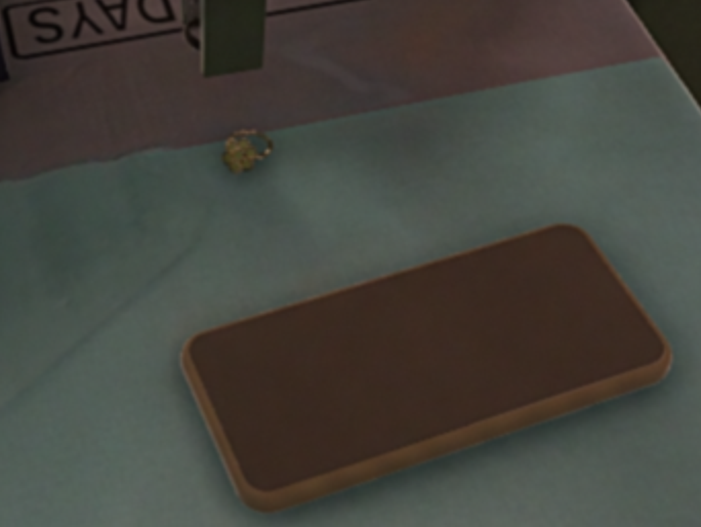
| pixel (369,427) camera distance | 20.8 in. |
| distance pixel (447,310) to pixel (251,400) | 3.1 in. |
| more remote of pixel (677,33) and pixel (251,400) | Pixel (677,33). |
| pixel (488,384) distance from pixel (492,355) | 0.5 in. |
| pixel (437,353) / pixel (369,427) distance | 1.6 in. |
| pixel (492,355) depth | 21.6 in. |
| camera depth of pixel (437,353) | 21.6 in. |
